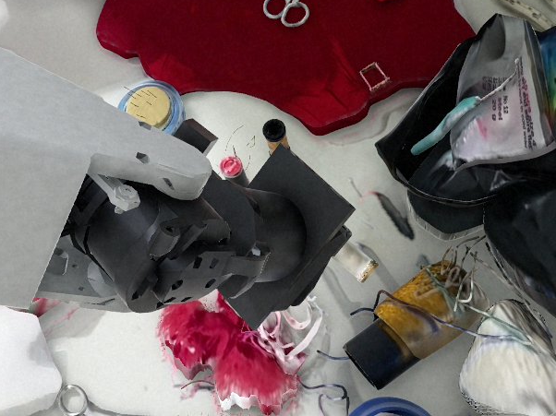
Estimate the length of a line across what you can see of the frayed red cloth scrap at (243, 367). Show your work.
Physical size ≈ 12.9 cm
Opposite edges: (163, 310), (288, 400)
Size in the image = √((288 - 163)² + (400 - 310)²) = 154 px
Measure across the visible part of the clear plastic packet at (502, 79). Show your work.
Physical size ≈ 10.6 cm
Opposite edges: (502, 14), (502, 163)
Size in the image = 163 - 14 = 149 px
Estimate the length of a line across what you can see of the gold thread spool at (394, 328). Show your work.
Physical size ≈ 5.1 cm
Opposite edges: (377, 304), (418, 361)
Size in the image = √((418 - 377)² + (361 - 304)²) = 70 px
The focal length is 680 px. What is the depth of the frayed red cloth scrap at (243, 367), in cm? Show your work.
Depth = focal length × physical size / size in the image = 680 × 12.9 / 154 = 57.0 cm
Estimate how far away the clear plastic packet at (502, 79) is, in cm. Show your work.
Depth = focal length × physical size / size in the image = 680 × 10.6 / 149 = 48.4 cm
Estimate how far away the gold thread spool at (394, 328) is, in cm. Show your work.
Depth = focal length × physical size / size in the image = 680 × 5.1 / 70 = 49.5 cm
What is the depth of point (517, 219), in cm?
48.0
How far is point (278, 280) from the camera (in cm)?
42.7
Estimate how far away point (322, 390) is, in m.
0.554
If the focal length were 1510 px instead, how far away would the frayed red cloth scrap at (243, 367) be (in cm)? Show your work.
Depth = focal length × physical size / size in the image = 1510 × 12.9 / 154 = 126.5 cm
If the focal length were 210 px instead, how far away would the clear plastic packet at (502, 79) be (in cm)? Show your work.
Depth = focal length × physical size / size in the image = 210 × 10.6 / 149 = 14.9 cm
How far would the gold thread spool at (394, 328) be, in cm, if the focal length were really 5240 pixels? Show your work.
Depth = focal length × physical size / size in the image = 5240 × 5.1 / 70 = 381.8 cm
